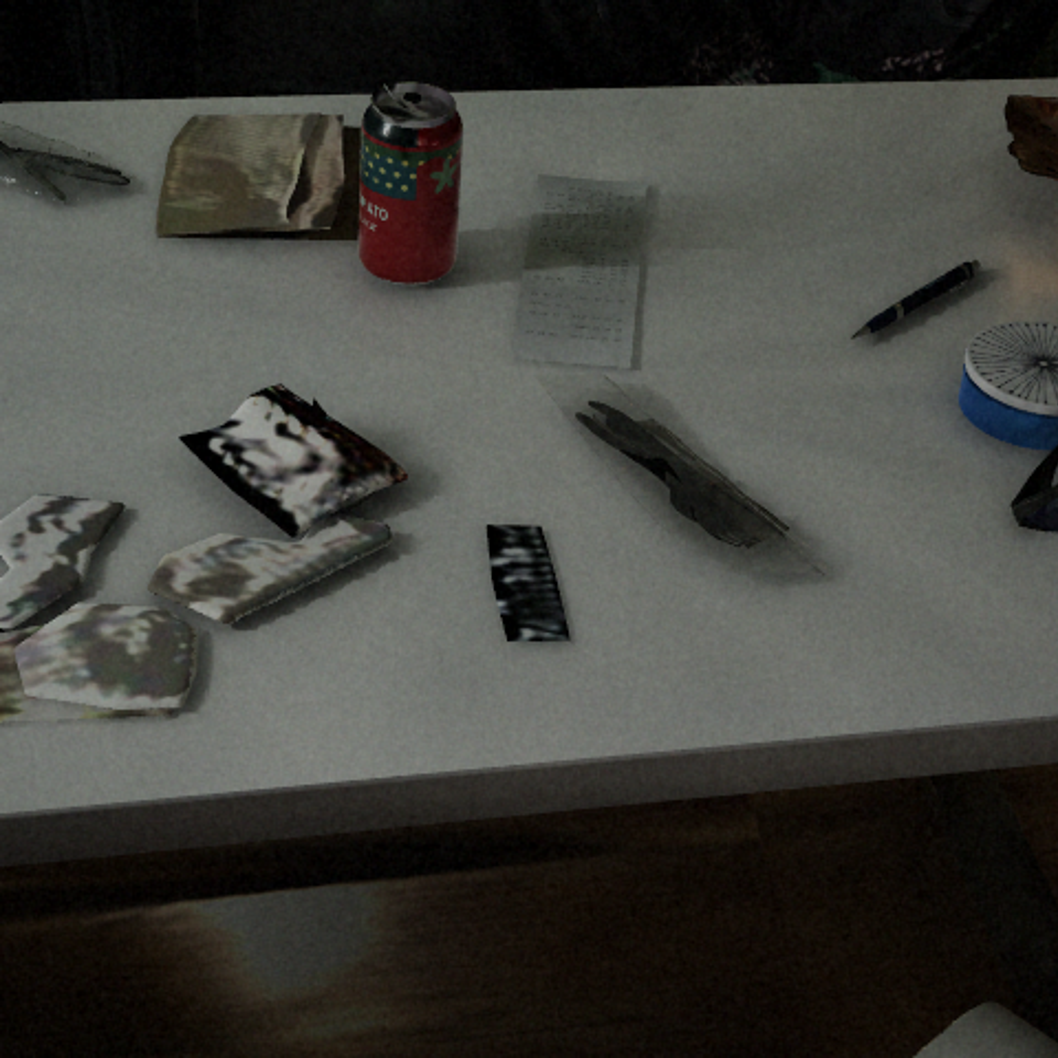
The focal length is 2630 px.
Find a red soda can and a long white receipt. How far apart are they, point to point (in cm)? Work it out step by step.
Red soda can: pixel (408, 113), depth: about 169.2 cm
Long white receipt: pixel (571, 318), depth: about 173.0 cm
Difference across the image: about 16.5 cm
Depth difference = 173.0 - 169.2 = 3.8 cm
Total distance = sqrt(difference across the image^2 + depth difference^2) = sqrt(16.5^2 + 3.8^2) = 16.9 cm
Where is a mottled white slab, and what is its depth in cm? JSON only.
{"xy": [128, 679], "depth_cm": 138.3}
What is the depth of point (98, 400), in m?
1.60
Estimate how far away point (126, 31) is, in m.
2.03
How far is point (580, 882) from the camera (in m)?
2.36
